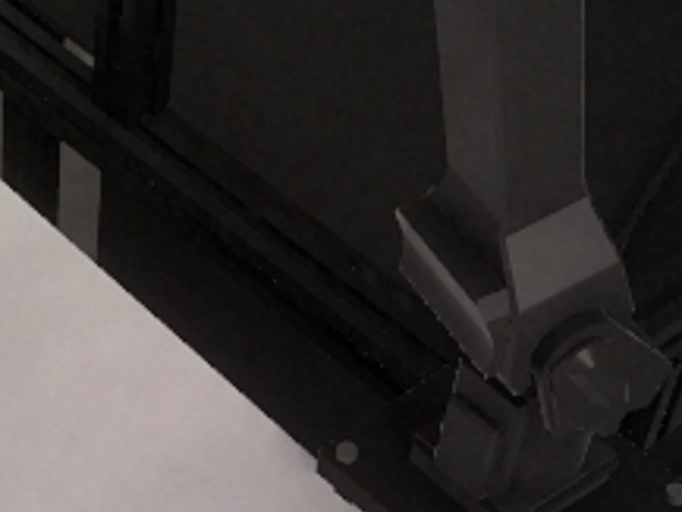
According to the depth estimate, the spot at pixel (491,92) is 673 mm from the camera.
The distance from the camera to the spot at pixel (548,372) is 756 mm.
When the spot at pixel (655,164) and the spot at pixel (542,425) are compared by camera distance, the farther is the spot at pixel (655,164).
